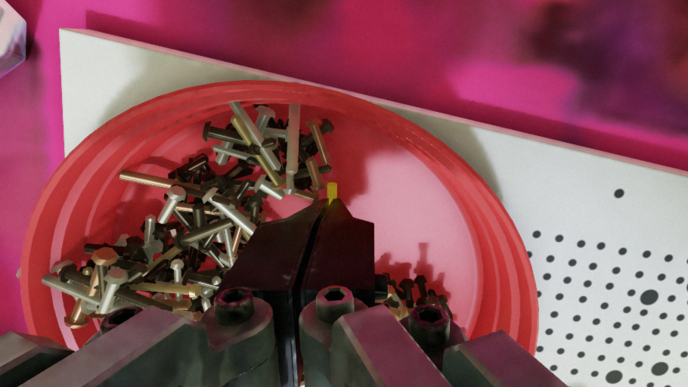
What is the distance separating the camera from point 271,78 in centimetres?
11.7

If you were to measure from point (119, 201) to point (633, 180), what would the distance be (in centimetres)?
15.5

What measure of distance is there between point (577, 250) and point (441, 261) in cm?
4.4

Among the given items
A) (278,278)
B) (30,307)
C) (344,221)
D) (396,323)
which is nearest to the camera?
(396,323)

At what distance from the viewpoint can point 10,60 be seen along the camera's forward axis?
5.01 inches

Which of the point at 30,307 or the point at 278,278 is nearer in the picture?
the point at 278,278

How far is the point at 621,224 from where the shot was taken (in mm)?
124

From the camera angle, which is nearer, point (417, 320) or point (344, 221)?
point (417, 320)

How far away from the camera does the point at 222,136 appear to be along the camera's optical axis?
10.7 centimetres

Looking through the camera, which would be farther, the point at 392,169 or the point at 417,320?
the point at 392,169

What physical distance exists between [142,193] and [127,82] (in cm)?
3.3

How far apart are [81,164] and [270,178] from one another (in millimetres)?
45

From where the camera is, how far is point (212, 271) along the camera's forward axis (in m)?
0.129

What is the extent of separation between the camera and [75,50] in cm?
11.8

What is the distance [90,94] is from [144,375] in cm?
10.5

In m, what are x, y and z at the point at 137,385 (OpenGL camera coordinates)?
(-0.020, -0.019, -0.043)

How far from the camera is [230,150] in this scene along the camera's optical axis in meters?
0.115

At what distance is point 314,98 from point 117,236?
82 millimetres

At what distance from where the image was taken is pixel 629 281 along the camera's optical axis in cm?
13.1

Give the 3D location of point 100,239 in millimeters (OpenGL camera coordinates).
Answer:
(-72, -13, -129)

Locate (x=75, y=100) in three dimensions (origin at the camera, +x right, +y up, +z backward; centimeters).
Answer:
(-7.7, 2.7, -12.3)

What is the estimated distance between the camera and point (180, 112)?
101mm

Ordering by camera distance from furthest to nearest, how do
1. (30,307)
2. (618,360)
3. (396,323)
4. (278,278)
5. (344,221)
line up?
(618,360), (30,307), (344,221), (278,278), (396,323)
